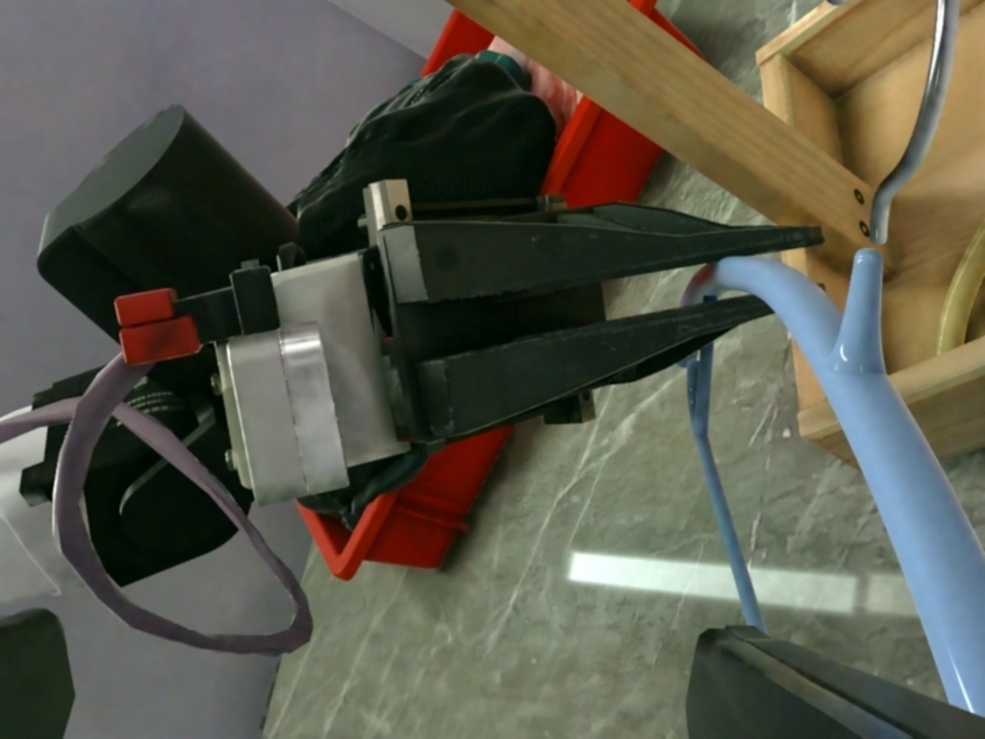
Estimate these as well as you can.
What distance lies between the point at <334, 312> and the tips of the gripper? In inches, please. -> About 7.8 in.
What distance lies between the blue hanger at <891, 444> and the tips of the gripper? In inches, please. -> About 3.8 in.
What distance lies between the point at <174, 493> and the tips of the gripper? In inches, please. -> About 11.3 in.
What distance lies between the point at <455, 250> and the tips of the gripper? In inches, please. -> About 7.6 in.
